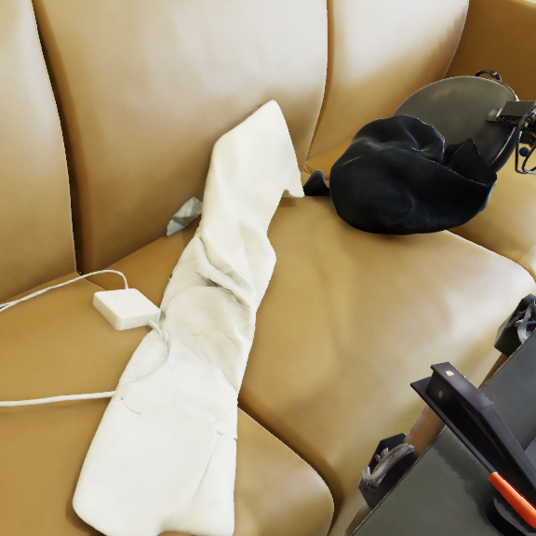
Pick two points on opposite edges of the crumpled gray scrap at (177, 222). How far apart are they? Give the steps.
True size ≈ 8.5 cm
Edge pixels: (165, 235), (199, 201)
Size in pixels = √((199 - 165)² + (235 - 201)²) = 48 px
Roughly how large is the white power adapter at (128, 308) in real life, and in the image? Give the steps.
True size ≈ 8.0 cm
Edge pixels: (100, 311), (156, 306)
Size in pixels = √((156 - 100)² + (311 - 306)²) = 56 px
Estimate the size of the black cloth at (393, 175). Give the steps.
True size ≈ 24.5 cm
Edge pixels: (341, 156), (482, 210)
Size in pixels = √((482 - 341)² + (210 - 156)²) = 151 px
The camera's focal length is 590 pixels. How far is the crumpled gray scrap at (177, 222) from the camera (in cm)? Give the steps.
Depth = focal length × true size / size in pixels = 590 × 8.5 / 48 = 104.5 cm
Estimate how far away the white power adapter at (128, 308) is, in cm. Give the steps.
Depth = focal length × true size / size in pixels = 590 × 8.0 / 56 = 84.3 cm
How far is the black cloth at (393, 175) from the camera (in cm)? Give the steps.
Depth = focal length × true size / size in pixels = 590 × 24.5 / 151 = 95.7 cm
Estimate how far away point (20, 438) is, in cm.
66.0
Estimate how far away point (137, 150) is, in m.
0.881
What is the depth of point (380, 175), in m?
0.983
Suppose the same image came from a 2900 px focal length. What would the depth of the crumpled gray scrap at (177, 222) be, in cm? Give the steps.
Depth = focal length × true size / size in pixels = 2900 × 8.5 / 48 = 513.5 cm
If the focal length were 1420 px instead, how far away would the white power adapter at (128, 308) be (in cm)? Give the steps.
Depth = focal length × true size / size in pixels = 1420 × 8.0 / 56 = 202.9 cm
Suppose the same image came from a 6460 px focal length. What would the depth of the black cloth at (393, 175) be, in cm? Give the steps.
Depth = focal length × true size / size in pixels = 6460 × 24.5 / 151 = 1048.1 cm
